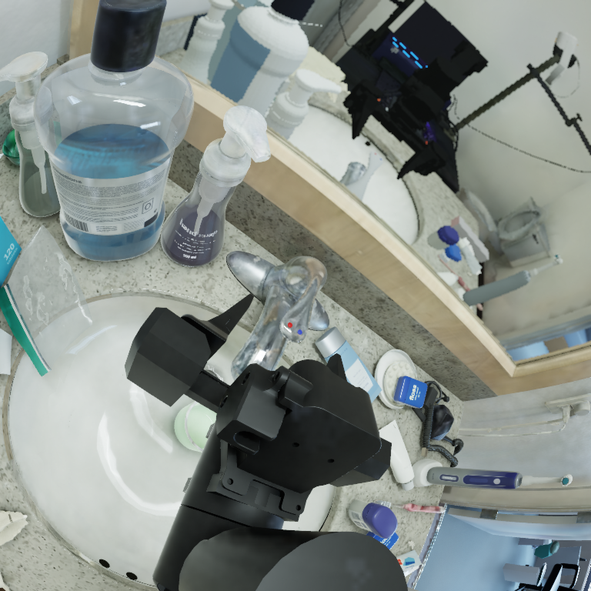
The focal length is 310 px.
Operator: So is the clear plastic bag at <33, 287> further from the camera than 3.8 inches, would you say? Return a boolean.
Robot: True
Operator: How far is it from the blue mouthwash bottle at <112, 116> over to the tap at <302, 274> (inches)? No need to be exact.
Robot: 9 inches.
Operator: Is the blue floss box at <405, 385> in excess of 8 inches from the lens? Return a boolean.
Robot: True
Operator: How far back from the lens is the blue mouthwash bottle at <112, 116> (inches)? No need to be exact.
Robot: 5 inches.
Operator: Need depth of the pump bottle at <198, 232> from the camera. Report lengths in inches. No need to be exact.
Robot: 12 inches.
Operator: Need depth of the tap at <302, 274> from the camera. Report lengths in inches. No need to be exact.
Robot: 12 inches.
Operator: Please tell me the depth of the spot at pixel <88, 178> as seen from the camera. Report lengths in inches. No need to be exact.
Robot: 7 inches.
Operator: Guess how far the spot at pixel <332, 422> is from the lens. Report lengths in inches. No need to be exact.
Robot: 4 inches.
